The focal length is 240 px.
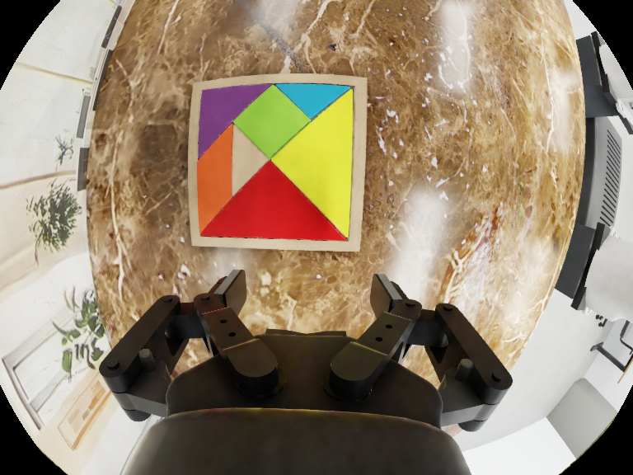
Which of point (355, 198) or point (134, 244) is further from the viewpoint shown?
point (134, 244)

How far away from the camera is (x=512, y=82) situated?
0.18 meters

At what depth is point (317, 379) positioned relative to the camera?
0.06m

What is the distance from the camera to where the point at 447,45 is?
0.17 meters

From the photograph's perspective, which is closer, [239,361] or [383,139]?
[239,361]

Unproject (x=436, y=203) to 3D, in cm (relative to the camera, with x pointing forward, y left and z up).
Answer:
(21.5, -11.8, 3.4)

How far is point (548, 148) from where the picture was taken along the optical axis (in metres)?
0.20

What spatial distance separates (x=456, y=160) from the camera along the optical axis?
0.669 ft

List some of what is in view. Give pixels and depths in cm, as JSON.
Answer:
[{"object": "square wooden tray", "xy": [357, 187], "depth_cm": 19.9}]

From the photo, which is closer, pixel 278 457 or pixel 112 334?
pixel 278 457

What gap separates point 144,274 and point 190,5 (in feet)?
1.05

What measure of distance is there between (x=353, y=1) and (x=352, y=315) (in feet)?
1.10

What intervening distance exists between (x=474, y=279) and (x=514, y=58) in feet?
0.95

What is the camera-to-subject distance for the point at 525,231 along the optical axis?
0.22 meters

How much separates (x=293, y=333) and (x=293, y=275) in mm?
146

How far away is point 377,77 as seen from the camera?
18.4cm

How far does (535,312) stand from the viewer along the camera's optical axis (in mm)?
257

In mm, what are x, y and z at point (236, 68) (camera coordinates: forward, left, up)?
(180, 76, 161)
